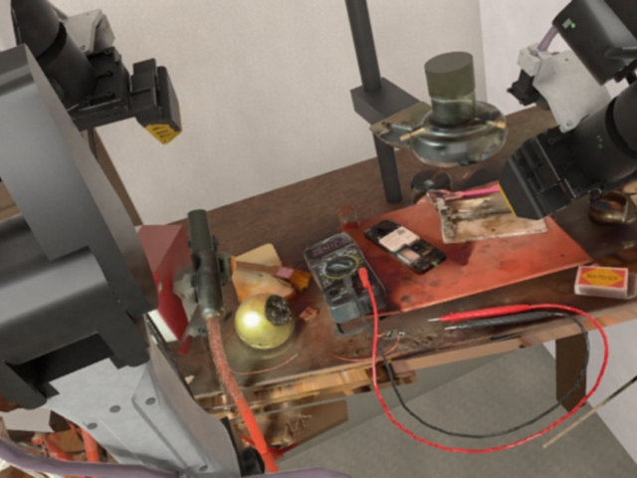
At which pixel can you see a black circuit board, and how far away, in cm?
(401, 241), 79.3 cm

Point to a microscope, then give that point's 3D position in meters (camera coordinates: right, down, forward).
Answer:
[450, 117], at (0.137, -0.127, 0.643)

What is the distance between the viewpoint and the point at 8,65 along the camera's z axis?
0.211m

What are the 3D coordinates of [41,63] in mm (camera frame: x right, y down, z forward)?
(-203, -129, 442)

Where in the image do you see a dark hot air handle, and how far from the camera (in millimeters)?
(216,307), 705 millimeters

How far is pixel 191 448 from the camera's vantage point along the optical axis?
0.367 metres

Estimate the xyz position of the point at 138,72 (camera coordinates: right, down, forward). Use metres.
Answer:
(-0.154, -0.143, 0.521)

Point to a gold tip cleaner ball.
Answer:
(276, 323)

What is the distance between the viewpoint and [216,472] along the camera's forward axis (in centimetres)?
40.0

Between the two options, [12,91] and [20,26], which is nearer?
[12,91]

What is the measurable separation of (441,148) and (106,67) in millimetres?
337

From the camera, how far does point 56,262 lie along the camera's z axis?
24.1cm

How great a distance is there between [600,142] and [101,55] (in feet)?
1.327

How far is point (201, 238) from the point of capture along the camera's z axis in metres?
0.729

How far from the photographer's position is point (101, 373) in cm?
28.6

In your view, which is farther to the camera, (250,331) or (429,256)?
(429,256)

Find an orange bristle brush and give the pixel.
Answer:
(301,277)

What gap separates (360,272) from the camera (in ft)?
2.358

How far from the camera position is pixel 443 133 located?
0.645 metres

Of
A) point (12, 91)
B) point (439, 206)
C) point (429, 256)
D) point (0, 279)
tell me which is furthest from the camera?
point (439, 206)

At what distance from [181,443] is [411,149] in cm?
43.2

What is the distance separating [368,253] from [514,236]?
181 millimetres
